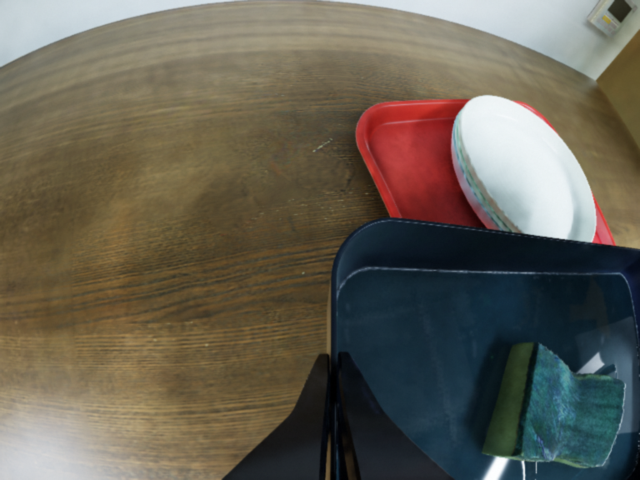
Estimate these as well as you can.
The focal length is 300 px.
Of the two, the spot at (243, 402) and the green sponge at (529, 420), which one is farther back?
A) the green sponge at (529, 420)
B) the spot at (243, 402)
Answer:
B
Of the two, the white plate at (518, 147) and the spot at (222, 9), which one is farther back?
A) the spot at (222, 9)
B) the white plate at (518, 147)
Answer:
A
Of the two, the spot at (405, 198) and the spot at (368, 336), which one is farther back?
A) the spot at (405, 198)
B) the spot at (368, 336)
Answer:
A
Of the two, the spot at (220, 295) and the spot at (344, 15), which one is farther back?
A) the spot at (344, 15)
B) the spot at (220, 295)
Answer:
A
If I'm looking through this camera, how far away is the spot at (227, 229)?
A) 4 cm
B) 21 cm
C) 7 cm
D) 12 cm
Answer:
B
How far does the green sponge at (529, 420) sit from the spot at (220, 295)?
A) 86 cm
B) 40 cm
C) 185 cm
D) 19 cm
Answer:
D
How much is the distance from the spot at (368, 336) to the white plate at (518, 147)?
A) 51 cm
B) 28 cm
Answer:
B
